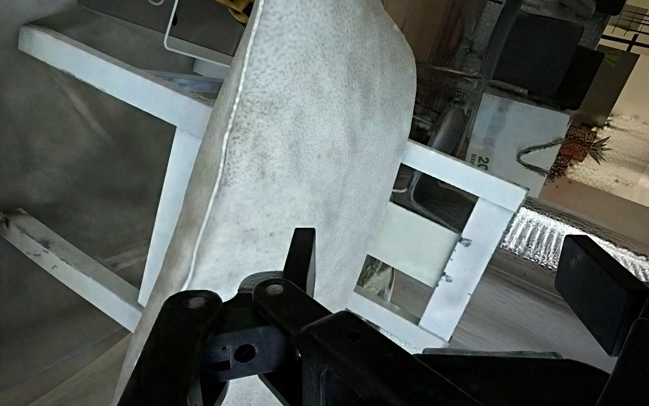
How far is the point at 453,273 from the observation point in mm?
593

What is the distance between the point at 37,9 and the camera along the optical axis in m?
0.458

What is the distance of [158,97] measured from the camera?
16.13 inches

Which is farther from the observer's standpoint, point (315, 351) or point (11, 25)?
point (11, 25)

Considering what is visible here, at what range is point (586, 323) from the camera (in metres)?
0.138

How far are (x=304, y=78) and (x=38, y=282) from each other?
0.582m

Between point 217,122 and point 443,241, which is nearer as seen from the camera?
point 217,122

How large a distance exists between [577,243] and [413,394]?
98 millimetres

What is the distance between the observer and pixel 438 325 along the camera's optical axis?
61.5 cm

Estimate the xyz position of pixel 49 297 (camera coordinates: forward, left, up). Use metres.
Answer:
(0.683, 0.420, -0.144)

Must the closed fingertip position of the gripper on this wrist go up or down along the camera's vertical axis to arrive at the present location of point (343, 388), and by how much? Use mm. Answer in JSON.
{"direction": "down", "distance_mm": 27}

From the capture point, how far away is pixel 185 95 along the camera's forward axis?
397mm

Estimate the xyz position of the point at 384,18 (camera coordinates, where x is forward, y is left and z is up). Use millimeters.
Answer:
(373, -50, 153)

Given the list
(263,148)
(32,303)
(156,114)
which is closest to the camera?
(263,148)

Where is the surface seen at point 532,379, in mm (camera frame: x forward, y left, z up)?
(88, -41, -35)

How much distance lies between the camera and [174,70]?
682 millimetres

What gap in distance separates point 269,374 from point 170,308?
0.032 m

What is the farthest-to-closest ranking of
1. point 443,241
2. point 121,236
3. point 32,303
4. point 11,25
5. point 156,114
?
point 121,236 → point 32,303 → point 443,241 → point 11,25 → point 156,114

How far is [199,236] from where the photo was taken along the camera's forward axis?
29.7cm

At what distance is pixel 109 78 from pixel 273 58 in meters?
0.238

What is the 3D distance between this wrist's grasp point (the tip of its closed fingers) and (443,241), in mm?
448

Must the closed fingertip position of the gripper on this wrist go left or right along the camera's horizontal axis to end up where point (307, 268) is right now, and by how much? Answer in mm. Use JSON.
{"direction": "left", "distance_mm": 44}

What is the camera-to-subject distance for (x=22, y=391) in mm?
708

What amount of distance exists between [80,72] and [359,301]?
1.495ft

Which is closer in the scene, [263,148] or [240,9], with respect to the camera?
[263,148]

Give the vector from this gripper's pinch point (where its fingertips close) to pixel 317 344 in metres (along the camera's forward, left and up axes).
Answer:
(-0.080, 0.041, -0.014)
